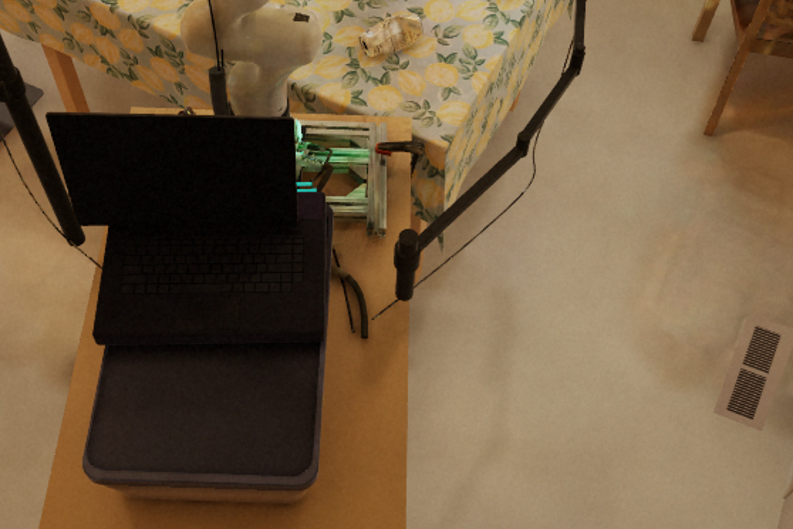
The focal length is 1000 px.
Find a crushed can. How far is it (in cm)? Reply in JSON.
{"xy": [408, 33], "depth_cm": 233.7}
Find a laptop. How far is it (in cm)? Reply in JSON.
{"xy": [186, 256], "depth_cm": 169.9}
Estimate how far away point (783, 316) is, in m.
2.862
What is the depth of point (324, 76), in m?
2.311
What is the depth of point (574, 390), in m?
2.716
